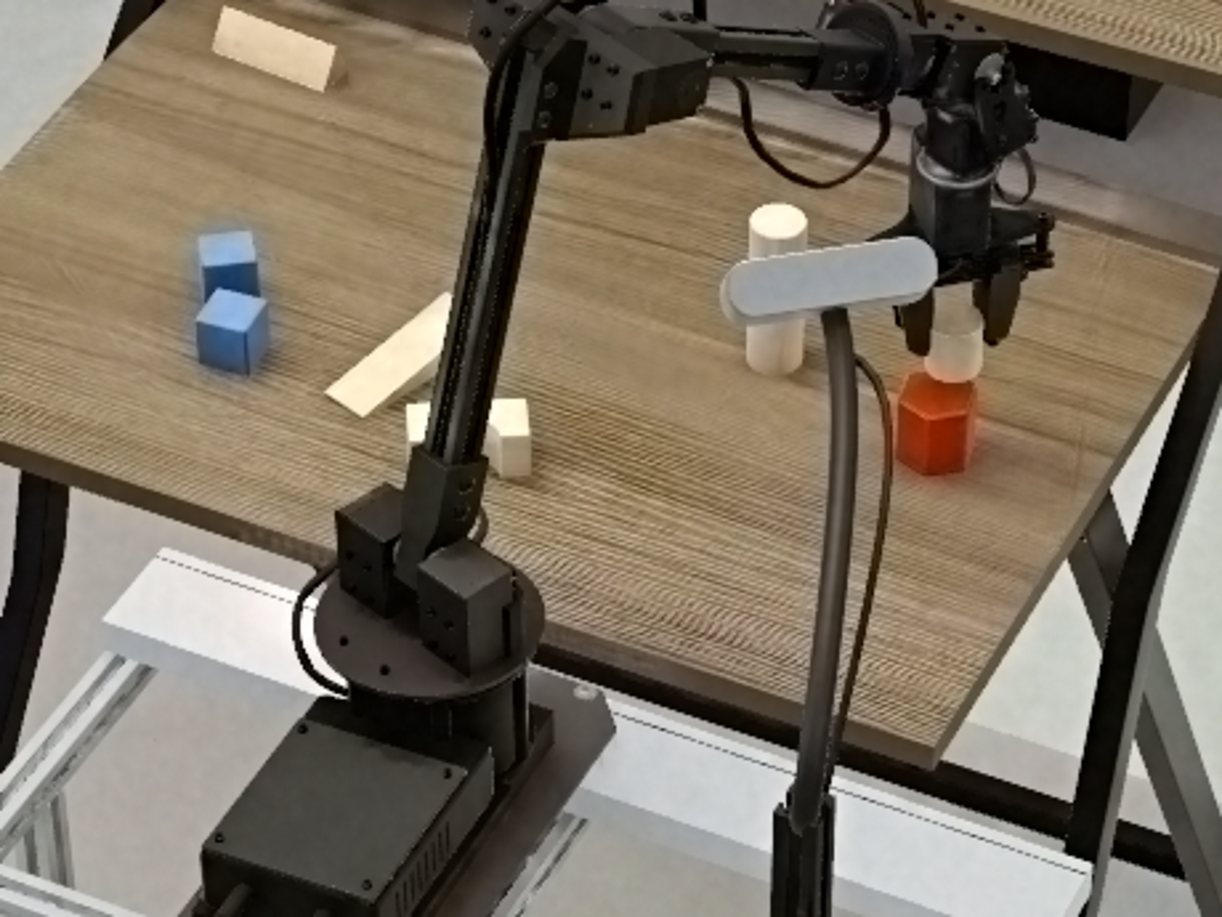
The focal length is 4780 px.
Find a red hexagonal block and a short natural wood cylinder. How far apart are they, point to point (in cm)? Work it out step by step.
Red hexagonal block: at (949, 445), depth ≈ 242.0 cm
Short natural wood cylinder: at (949, 338), depth ≈ 238.6 cm
Gap across the image ≈ 5.2 cm
Depth gap = 242.0 - 238.6 = 3.4 cm
Straight-line distance = √(gap across the image² + depth gap²) = √(5.2² + 3.4²) = 6.2 cm
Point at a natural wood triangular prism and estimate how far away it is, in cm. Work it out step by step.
Location: (322, 57)
Edges: (217, 28), (342, 74)
Apparent span = √((342 - 217)² + (74 - 28)²) = 133 px
Physical span ≈ 7.8 cm
Depth = focal length × physical span / apparent span = 4780 × 7.8 / 133 = 280.3 cm
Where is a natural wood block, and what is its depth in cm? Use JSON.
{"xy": [354, 392], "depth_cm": 246.0}
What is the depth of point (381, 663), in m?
2.175
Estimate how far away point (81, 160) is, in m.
2.606
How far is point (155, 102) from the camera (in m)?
2.648
